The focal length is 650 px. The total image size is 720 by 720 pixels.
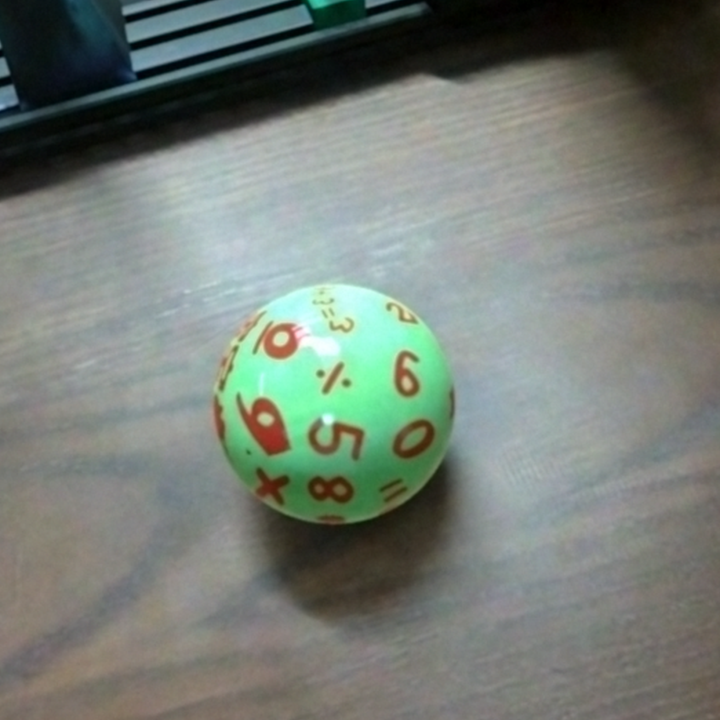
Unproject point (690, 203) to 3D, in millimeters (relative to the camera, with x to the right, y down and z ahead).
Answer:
(125, -59, 248)

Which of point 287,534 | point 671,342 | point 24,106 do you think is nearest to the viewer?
point 287,534

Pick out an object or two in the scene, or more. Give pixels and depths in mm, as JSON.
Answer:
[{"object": "green patterned ball", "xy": [355, 370], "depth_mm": 150}]

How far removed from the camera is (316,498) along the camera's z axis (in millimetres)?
156

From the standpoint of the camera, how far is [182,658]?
18.1 centimetres

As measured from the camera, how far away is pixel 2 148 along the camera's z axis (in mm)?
277

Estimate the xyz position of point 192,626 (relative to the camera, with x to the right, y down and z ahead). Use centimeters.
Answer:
(-4.9, 7.8, 18.6)

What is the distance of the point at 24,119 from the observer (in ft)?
0.876

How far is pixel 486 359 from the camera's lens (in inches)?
8.73

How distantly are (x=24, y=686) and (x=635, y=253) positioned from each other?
24.3 cm

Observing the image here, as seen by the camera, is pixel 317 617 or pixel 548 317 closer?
pixel 317 617

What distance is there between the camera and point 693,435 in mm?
202

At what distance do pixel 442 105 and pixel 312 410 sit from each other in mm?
188

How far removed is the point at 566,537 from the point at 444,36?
0.221 metres

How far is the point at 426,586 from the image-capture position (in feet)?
0.609

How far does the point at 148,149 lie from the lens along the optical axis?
28.7cm

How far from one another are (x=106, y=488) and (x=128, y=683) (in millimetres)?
60

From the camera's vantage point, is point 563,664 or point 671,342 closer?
point 563,664
